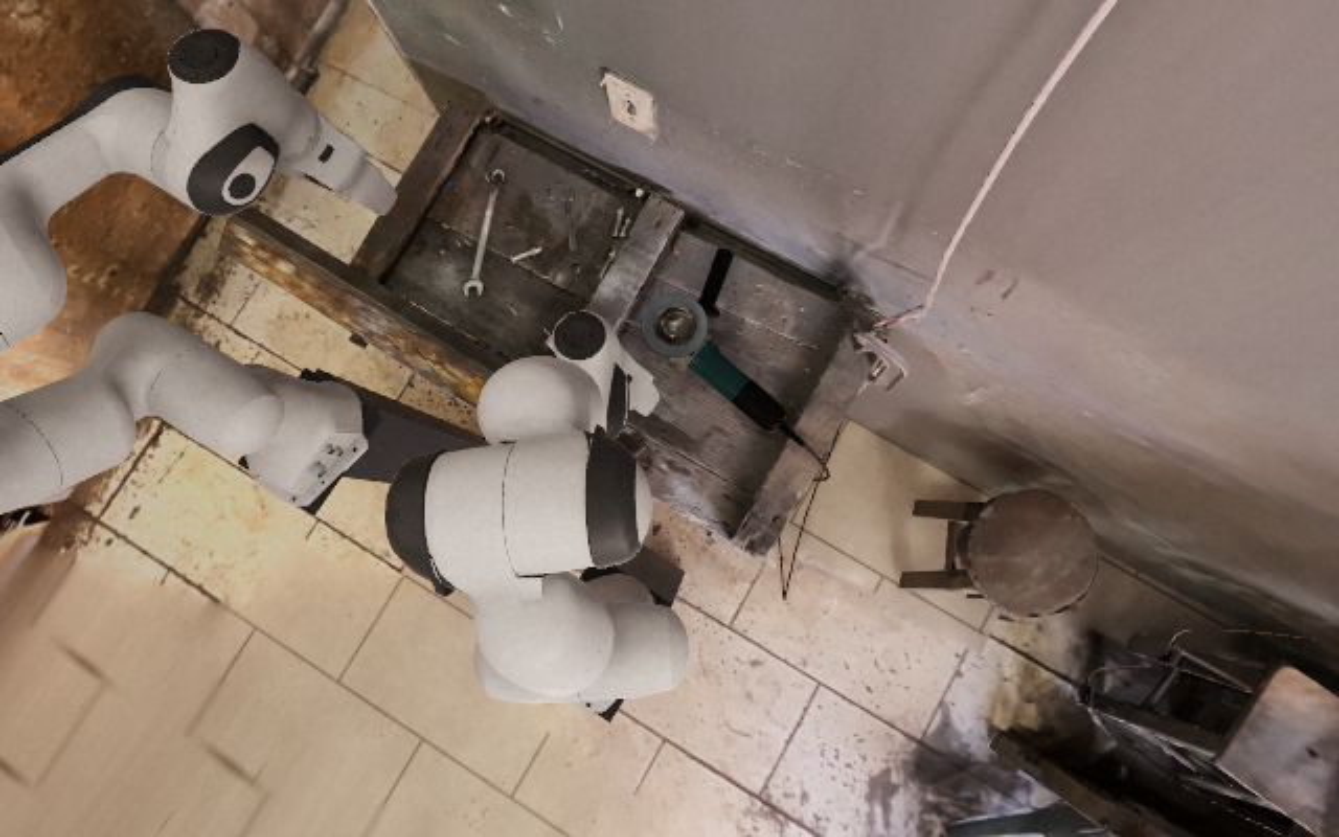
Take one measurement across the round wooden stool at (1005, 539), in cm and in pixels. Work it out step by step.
Real size: about 23.8 cm
Opposite edges: (993, 604), (1014, 492)
Apparent size = sqrt((1014 - 993)^2 + (604 - 492)^2) = 114 px
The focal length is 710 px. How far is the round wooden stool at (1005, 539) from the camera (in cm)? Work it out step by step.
Depth = focal length * real size / apparent size = 710 * 23.8 / 114 = 148.2 cm
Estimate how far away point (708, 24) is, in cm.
79.8
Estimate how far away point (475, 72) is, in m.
1.267
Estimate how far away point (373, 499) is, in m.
2.110
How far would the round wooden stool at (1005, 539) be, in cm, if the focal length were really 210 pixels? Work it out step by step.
Depth = focal length * real size / apparent size = 210 * 23.8 / 114 = 43.8 cm
